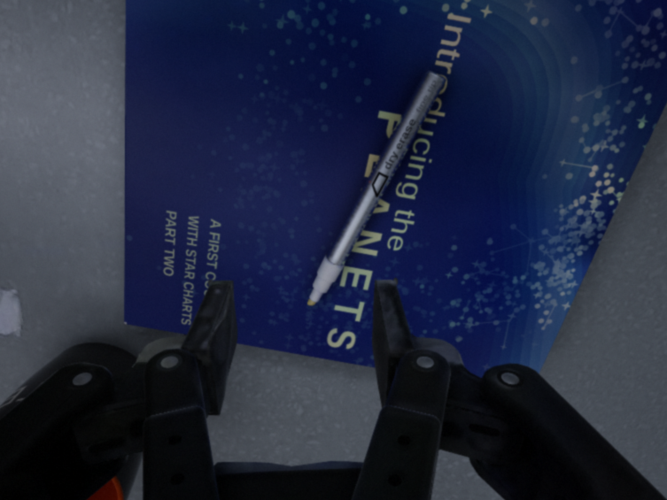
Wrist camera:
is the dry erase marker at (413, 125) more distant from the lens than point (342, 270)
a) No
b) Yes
a) No
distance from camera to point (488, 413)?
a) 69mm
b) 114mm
b) 114mm
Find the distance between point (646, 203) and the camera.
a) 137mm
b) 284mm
b) 284mm
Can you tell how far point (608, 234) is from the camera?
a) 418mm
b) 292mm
b) 292mm
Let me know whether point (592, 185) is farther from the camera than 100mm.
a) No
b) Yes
b) Yes
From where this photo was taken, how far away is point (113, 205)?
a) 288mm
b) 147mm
a) 288mm
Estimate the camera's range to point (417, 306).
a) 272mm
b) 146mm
a) 272mm
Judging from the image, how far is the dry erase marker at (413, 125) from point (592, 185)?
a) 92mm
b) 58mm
a) 92mm
